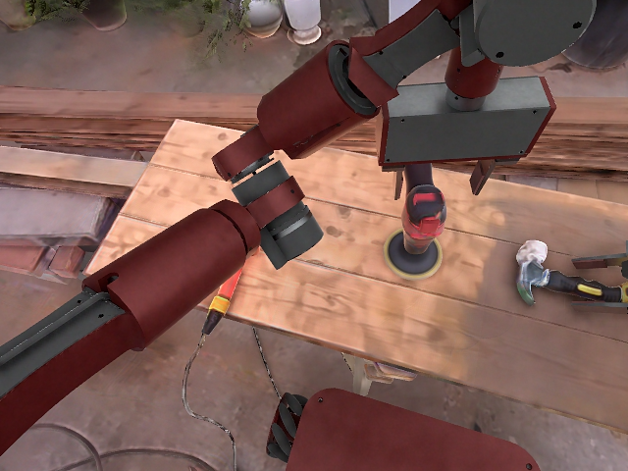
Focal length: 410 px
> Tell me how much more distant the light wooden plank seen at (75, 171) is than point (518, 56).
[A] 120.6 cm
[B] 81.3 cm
[B] 81.3 cm
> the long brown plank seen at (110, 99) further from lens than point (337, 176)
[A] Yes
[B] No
[A] Yes
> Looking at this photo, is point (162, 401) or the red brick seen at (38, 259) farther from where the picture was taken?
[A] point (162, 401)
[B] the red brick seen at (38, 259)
[A] point (162, 401)
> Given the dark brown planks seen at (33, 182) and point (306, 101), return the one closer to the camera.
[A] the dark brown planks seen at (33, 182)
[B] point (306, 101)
[B] point (306, 101)
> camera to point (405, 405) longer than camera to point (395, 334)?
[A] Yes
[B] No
[A] Yes
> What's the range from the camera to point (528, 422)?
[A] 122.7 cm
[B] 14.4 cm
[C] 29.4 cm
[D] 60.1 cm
[A] 122.7 cm
